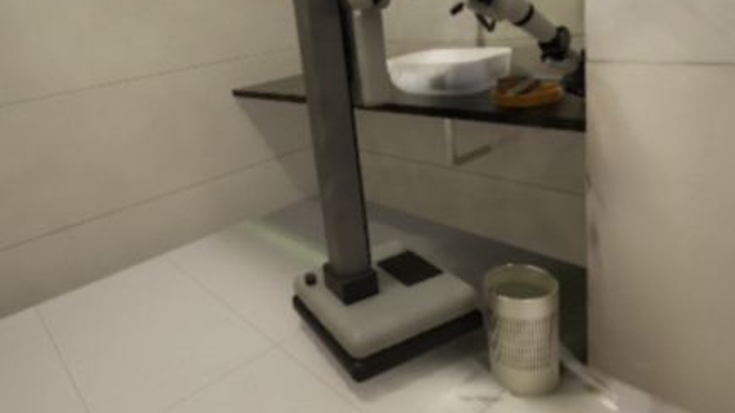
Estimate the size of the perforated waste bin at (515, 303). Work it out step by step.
Physical span ≈ 35.7 cm
Opposite edges: (520, 264), (520, 393)
Span in pixels = 393 − 264 = 129 px
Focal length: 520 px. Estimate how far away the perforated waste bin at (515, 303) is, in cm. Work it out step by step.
Depth = focal length × physical span / span in pixels = 520 × 35.7 / 129 = 143.9 cm
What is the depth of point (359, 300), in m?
1.680
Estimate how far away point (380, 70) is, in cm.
156.6
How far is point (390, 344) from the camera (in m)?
1.559
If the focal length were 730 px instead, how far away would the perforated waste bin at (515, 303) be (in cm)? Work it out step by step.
Depth = focal length × physical span / span in pixels = 730 × 35.7 / 129 = 202.0 cm
